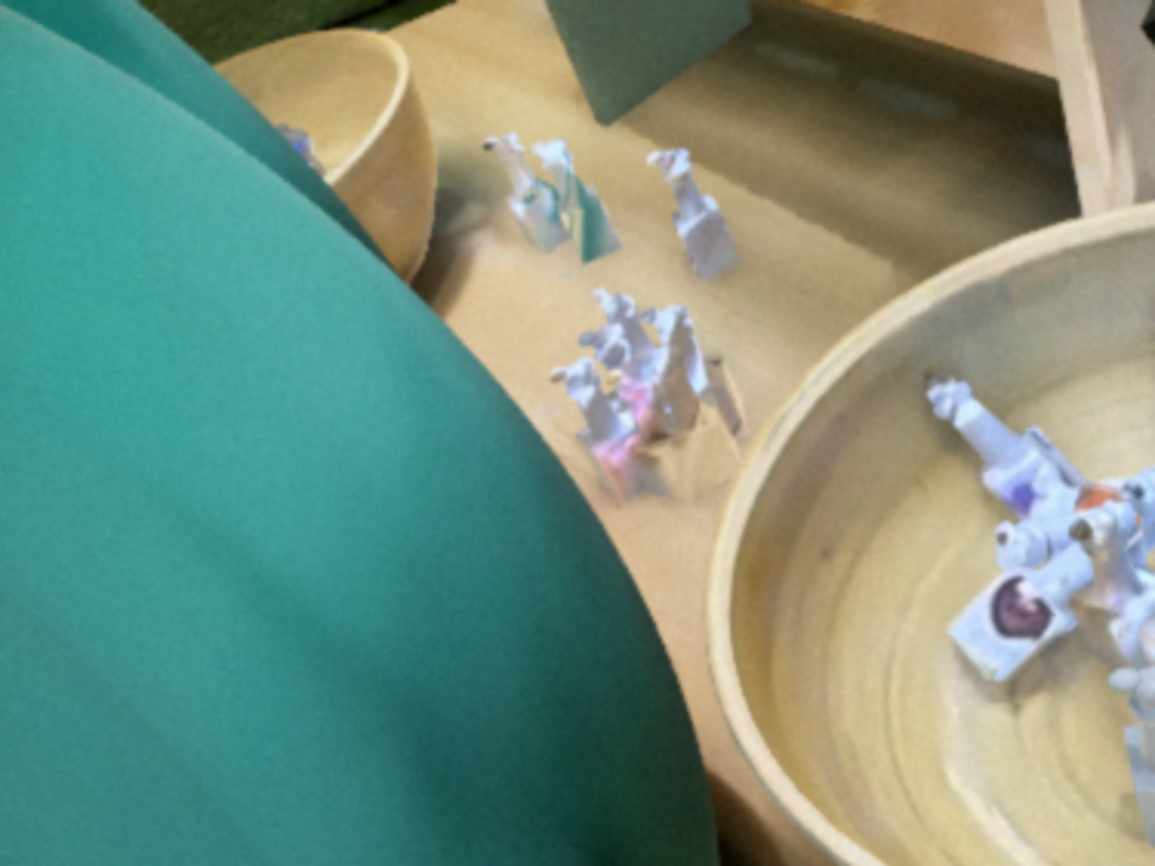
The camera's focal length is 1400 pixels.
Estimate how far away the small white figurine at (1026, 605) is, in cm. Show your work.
Actual size ≈ 3.0 cm
Endpoints: (1001, 576), (1057, 641)
Size in pixels = √((1057 - 1001)² + (641 - 576)²) = 86 px
Distance from the camera = focal length × actual size / size in pixels = 1400 × 3.0 / 86 = 48.8 cm
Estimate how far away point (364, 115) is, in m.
0.88
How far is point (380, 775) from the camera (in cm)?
21.7
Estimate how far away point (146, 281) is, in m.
0.23
